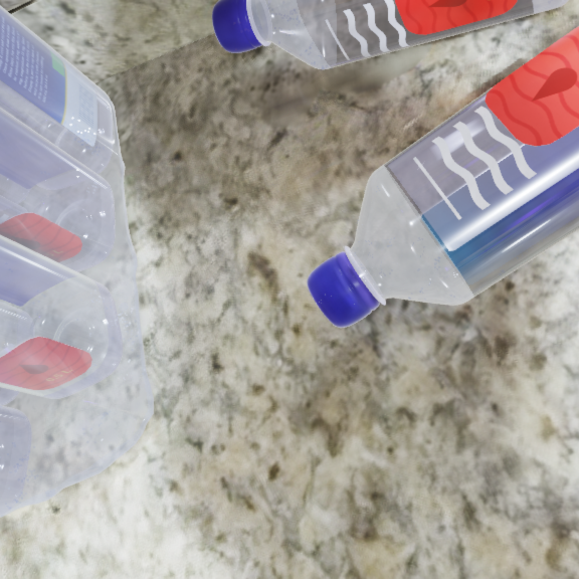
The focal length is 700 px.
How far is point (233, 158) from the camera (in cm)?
40.3
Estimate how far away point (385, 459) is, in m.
0.31
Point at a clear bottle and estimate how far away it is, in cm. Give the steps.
Position in the image: (513, 160)
Edge pixels: (478, 97), (574, 232)
Apparent size = sqrt((574 - 478)^2 + (232 - 97)^2) = 166 px
Real size ≈ 6.8 cm
Distance from the camera = focal length * real size / apparent size = 700 * 6.8 / 166 = 28.7 cm
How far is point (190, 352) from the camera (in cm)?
37.6
